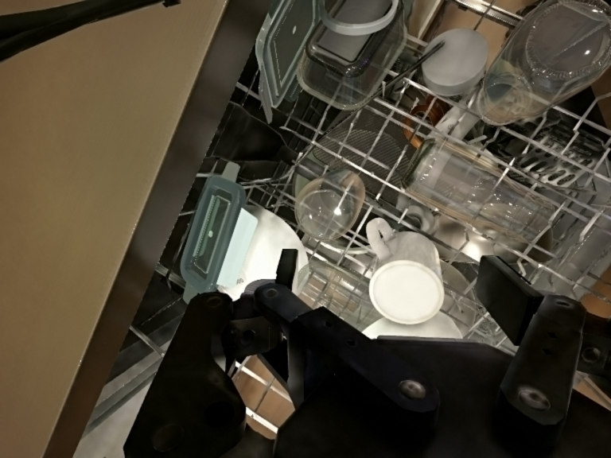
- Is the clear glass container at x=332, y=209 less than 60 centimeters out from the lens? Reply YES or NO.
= YES
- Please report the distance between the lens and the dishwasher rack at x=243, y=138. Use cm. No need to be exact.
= 44
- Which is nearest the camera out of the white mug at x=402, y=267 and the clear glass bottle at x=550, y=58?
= clear glass bottle
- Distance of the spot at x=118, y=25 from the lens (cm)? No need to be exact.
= 18
